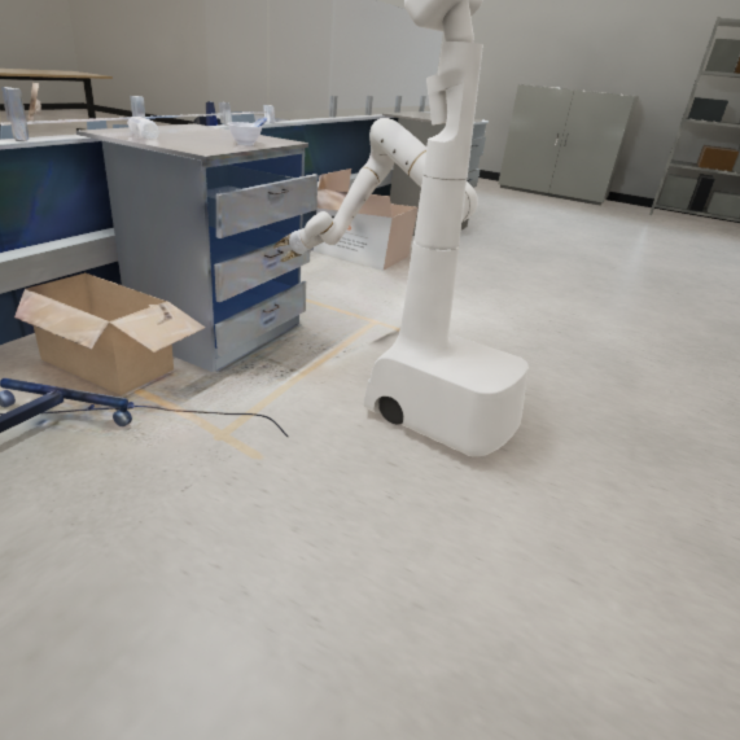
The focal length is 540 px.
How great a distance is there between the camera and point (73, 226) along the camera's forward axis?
2179mm

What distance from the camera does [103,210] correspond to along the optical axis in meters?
2.279

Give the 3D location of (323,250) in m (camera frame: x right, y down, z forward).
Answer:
(-0.319, -0.816, 3.718)

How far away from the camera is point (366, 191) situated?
6.859 ft

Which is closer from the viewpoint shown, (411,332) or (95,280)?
(411,332)

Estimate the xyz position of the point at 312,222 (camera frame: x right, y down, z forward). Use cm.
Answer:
(-21.3, -55.4, 203.5)

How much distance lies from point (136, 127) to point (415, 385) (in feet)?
4.658

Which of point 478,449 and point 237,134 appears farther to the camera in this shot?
point 237,134

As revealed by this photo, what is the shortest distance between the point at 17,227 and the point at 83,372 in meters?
0.578

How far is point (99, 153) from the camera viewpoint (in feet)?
7.173

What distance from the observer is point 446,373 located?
183.1cm

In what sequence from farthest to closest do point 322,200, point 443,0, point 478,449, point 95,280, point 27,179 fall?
point 322,200
point 95,280
point 27,179
point 478,449
point 443,0

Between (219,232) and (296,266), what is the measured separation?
1.902ft

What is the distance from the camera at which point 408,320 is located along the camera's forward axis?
6.295 ft

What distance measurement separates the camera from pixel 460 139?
5.356 ft

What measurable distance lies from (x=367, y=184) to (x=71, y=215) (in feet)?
3.910

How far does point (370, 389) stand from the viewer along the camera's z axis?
2006 mm
